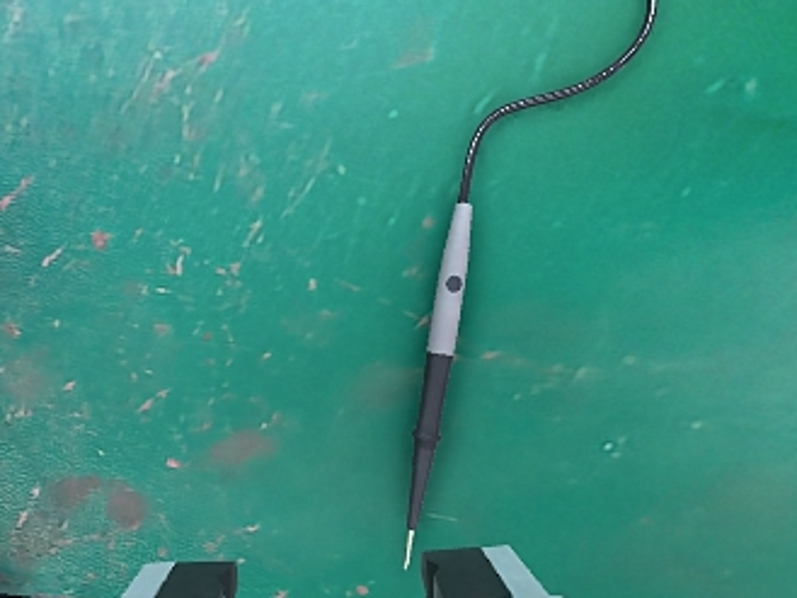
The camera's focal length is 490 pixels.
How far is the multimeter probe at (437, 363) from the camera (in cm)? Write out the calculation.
Physical span: about 13.5 cm
Opposite edges: (404, 568), (464, 203)
Span in the image = sqrt((464 - 404)^2 + (568 - 203)^2) = 370 px
Depth = focal length * physical span / span in the image = 490 * 13.5 / 370 = 17.9 cm
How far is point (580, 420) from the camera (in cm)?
18.7
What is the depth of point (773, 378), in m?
0.188
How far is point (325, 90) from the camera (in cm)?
17.8
